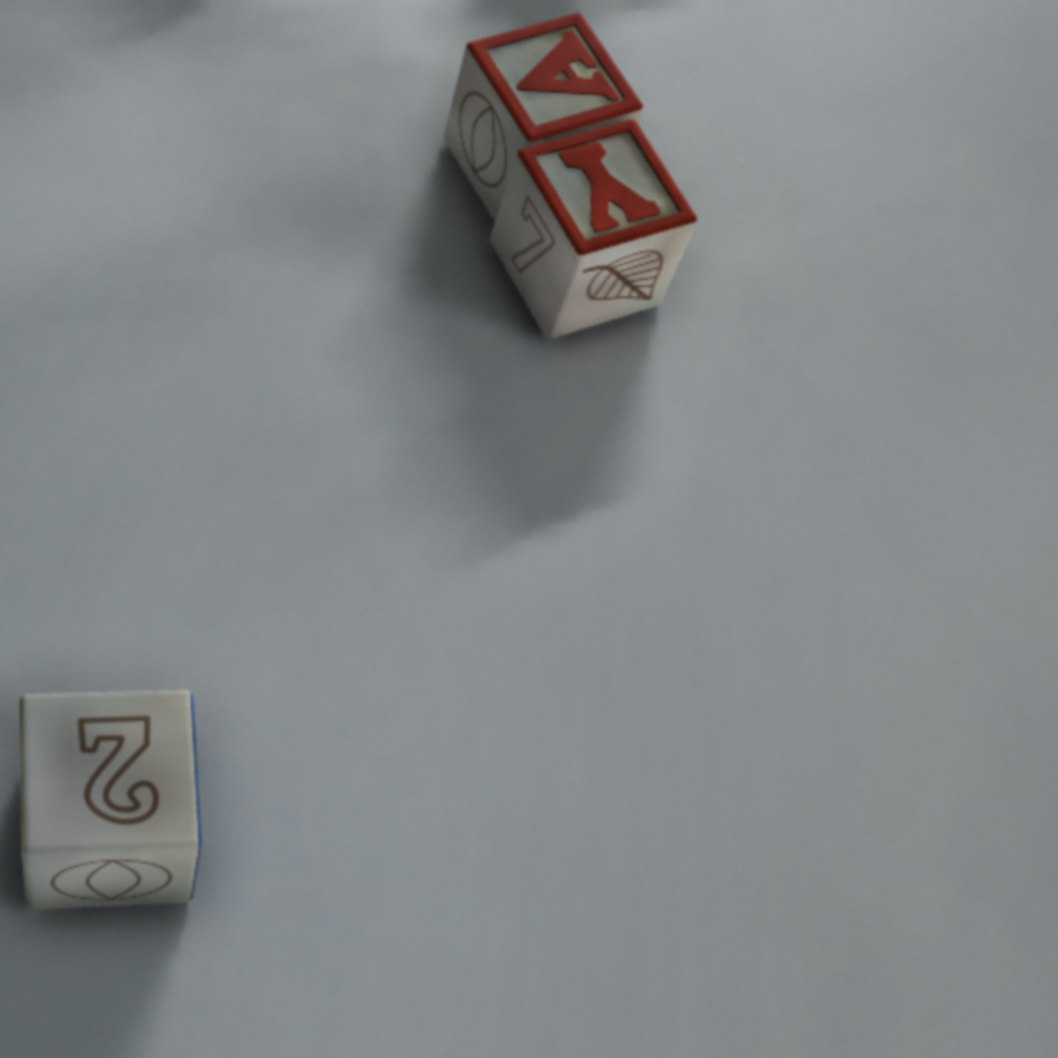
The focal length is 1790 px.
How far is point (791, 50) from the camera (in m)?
0.45
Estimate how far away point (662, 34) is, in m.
0.44
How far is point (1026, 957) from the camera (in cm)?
35.0
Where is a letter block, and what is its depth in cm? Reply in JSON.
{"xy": [584, 245], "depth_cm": 37.1}
